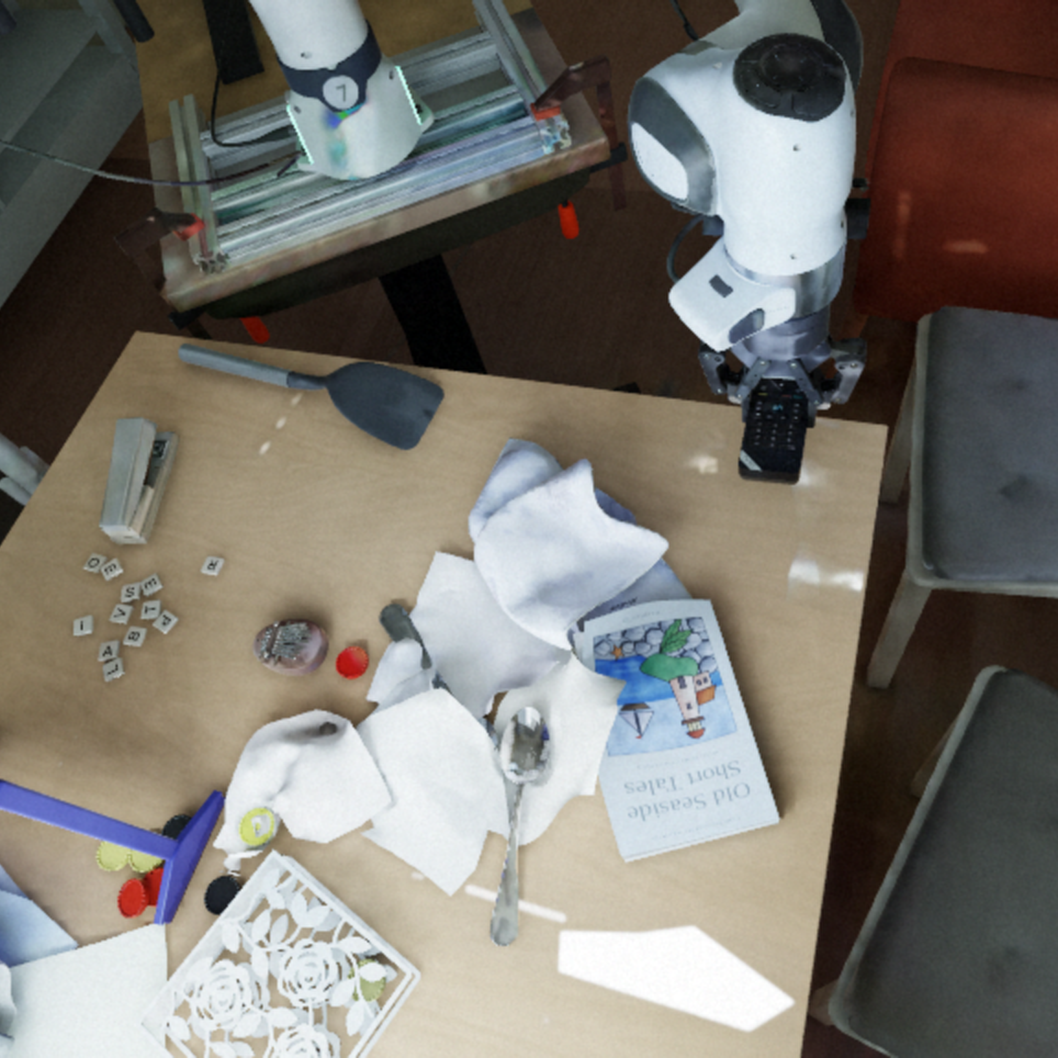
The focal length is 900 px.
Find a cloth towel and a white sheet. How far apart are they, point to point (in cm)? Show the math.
Cloth towel: at (575, 561), depth ≈ 83.3 cm
White sheet: at (423, 741), depth ≈ 76.3 cm
Offset across the image ≈ 19.8 cm
Depth offset = 83.3 - 76.3 = 7.0 cm
Total distance = sqrt(offset across the image^2 + depth offset^2) = sqrt(19.8^2 + 7.0^2) = 21.0 cm
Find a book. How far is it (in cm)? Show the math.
Pixel: (678, 748)
Edges: (634, 606), (701, 842)
Apparent size = sqrt((701 - 634)^2 + (842 - 606)^2) = 245 px
Physical size ≈ 20.2 cm
Depth = focal length * physical size / apparent size = 900 * 20.2 / 245 = 74.2 cm
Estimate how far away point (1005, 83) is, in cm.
118.5
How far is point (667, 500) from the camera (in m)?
0.882
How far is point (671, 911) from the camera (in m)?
0.700
